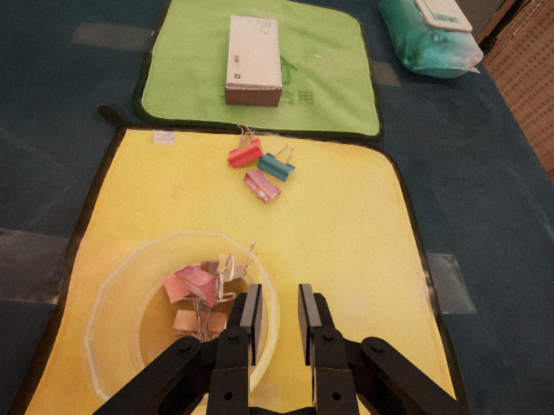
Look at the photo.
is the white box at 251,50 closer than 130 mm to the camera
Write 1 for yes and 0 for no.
0

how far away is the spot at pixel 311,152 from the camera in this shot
About 276 mm.

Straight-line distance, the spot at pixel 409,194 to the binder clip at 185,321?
About 231 mm.

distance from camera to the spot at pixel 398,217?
About 252 mm.

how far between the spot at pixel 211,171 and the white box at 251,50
About 157 mm.

